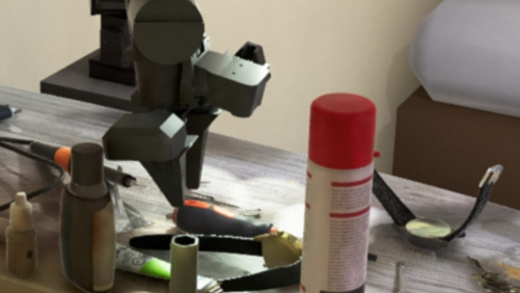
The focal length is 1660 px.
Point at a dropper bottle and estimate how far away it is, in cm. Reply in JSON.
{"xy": [19, 251], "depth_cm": 139.7}
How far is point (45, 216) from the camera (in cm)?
151.6
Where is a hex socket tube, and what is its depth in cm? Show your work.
Location: (186, 269)
Edge pixels: (170, 278), (196, 278)
Span in pixels = 196 - 170 = 26 px
Physical span ~ 2.1 cm
Distance = focal length * physical span / span in pixels = 1660 * 2.1 / 26 = 134.1 cm
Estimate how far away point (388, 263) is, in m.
1.45
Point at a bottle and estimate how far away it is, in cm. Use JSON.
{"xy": [88, 257], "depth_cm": 135.8}
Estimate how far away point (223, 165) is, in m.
1.64
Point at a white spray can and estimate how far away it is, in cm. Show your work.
Location: (339, 286)
Edge pixels: (302, 255), (367, 258)
Span in pixels = sqrt((367 - 302)**2 + (258 - 255)**2) = 65 px
Physical span ~ 5.0 cm
Distance = focal length * physical span / span in pixels = 1660 * 5.0 / 65 = 127.7 cm
